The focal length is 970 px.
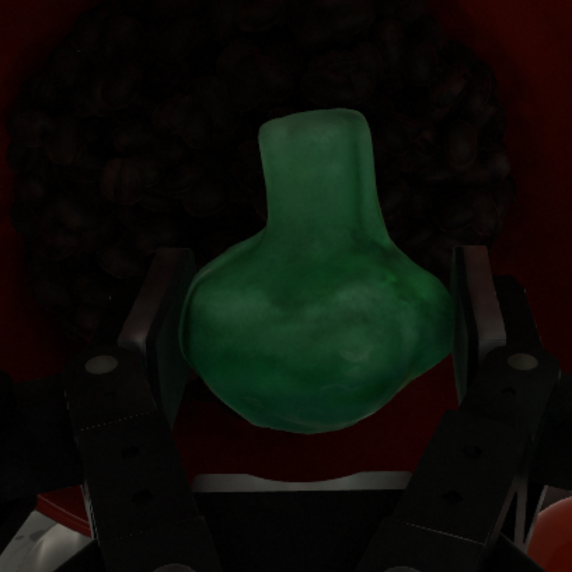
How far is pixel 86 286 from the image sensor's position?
22.9cm

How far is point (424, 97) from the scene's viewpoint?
0.223 m

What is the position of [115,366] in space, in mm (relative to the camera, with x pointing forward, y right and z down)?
(160, -27, 13)

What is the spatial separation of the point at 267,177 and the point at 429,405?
93 millimetres

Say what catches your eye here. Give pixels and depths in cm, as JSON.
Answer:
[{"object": "green toy broccoli", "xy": [271, 320], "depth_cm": 17.2}, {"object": "coffee bean", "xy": [466, 138], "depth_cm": 22.1}]

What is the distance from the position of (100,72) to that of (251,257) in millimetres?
59

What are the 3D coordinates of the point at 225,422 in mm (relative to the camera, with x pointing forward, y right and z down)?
(255, -15, 35)

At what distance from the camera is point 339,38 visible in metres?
0.212

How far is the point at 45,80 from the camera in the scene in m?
0.210

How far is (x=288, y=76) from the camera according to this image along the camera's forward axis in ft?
0.689

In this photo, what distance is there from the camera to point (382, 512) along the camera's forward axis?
0.421ft

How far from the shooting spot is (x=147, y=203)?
8.83 inches

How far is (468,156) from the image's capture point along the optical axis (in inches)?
8.80

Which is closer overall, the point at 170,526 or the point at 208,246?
the point at 170,526

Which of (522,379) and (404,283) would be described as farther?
(404,283)

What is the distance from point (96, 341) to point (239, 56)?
73 mm

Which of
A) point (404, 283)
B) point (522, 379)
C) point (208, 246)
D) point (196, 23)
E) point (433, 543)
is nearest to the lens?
point (433, 543)

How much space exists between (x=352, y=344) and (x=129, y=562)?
66 mm
